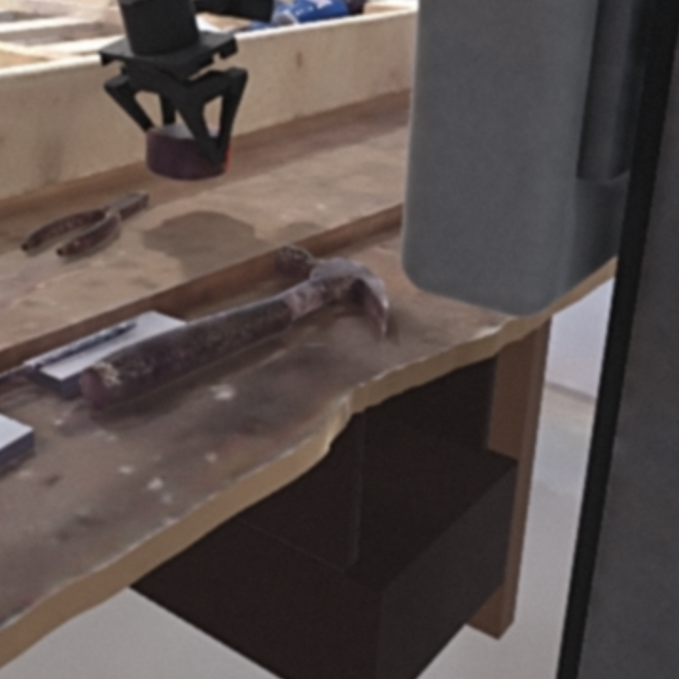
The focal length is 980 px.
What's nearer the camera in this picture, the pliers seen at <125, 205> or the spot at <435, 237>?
spot at <435, 237>
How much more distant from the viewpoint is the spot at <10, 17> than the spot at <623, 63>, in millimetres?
1369
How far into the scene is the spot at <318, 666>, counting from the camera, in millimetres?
780
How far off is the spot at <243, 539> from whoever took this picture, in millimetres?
786
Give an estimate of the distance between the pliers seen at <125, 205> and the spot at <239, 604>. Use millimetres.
341
